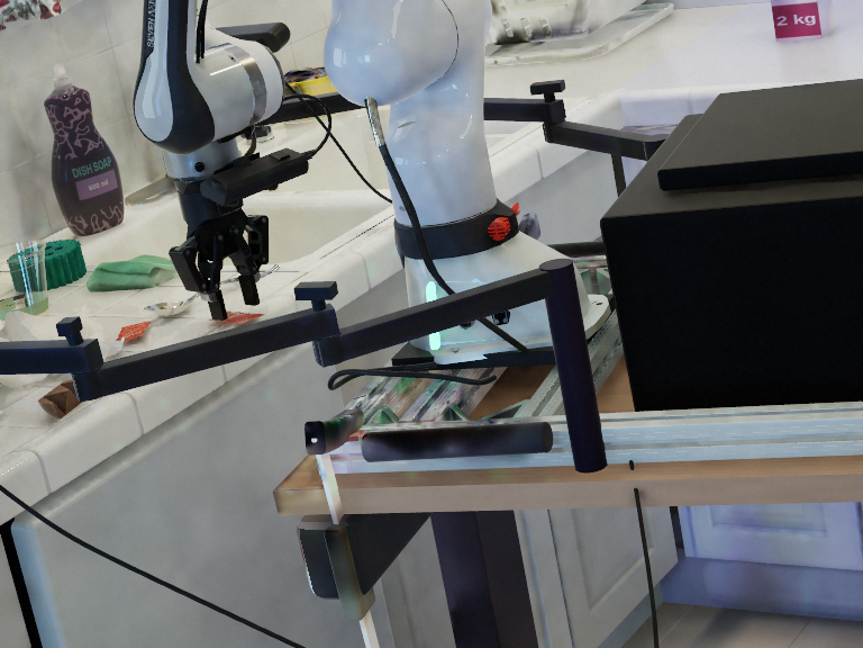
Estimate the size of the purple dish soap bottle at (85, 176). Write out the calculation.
True size ≈ 21.4 cm
Endpoints: (63, 88), (99, 232)
Size in the image = √((99 − 63)² + (232 − 88)²) = 148 px
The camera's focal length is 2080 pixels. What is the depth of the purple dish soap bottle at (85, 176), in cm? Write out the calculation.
Depth = focal length × true size ÷ size in the image = 2080 × 21.4 ÷ 148 = 300.8 cm
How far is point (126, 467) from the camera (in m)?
2.286
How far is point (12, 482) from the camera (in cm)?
215.1
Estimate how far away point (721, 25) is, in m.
3.621
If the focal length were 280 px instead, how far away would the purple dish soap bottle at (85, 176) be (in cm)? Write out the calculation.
Depth = focal length × true size ÷ size in the image = 280 × 21.4 ÷ 148 = 40.5 cm
